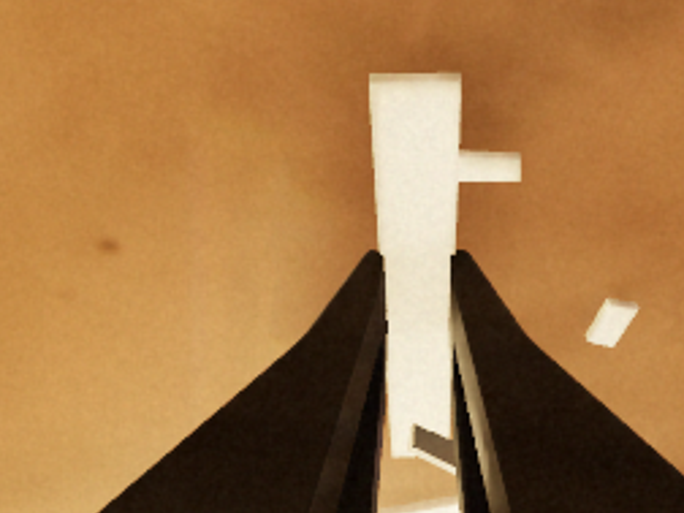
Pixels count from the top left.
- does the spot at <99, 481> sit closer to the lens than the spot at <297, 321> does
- no
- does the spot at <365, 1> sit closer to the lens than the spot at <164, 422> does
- yes
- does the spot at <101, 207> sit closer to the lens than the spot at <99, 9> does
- no
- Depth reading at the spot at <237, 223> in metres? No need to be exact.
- 0.14 m
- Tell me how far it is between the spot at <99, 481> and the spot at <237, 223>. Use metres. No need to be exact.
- 0.10 m
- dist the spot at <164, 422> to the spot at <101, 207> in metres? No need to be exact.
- 0.06 m
